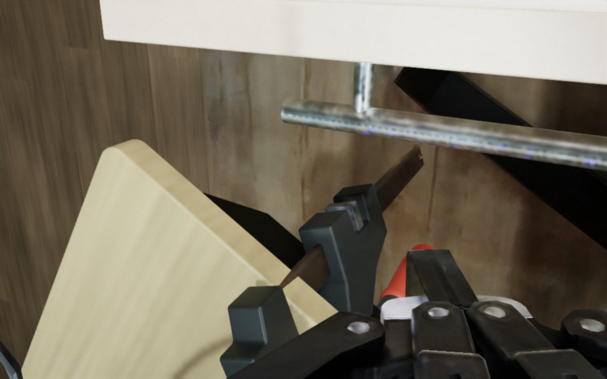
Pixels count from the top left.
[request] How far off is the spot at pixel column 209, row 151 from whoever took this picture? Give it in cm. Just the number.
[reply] 128.7
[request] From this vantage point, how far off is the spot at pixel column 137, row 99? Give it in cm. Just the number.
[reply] 133.7
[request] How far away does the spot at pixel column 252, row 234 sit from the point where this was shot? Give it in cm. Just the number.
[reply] 29.8
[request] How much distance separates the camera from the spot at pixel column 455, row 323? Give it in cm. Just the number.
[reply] 11.4
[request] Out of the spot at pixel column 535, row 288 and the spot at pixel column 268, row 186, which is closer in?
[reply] spot at pixel column 535, row 288
